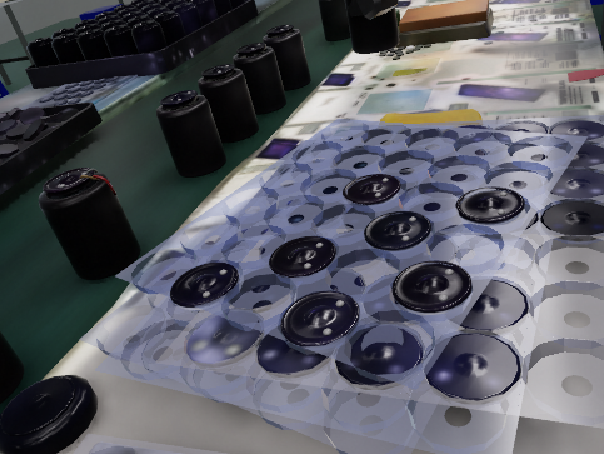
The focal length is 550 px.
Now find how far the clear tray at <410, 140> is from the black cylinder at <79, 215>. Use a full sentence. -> The segment joining the black cylinder at <79, 215> and the clear tray at <410, 140> has a length of 30.0 cm.
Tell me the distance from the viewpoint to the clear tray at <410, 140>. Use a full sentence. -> The image puts the clear tray at <410, 140> at a depth of 49.1 cm.
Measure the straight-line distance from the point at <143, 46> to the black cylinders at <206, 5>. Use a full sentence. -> The point at <143, 46> and the black cylinders at <206, 5> sit about 24.5 cm from each other.
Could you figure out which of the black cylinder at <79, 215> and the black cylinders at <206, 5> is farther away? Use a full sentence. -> Of the black cylinder at <79, 215> and the black cylinders at <206, 5>, the one farther from the camera is the black cylinders.
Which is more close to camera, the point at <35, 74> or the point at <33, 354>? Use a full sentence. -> Measured from the camera, the closer of the point at <35, 74> and the point at <33, 354> is the point at <33, 354>.
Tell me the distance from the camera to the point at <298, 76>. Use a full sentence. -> Seen from the camera, the point at <298, 76> lies at a depth of 91.1 cm.
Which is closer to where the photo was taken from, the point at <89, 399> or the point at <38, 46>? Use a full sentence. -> Comparing the point at <89, 399> with the point at <38, 46>, the nearer to the camera is the point at <89, 399>.
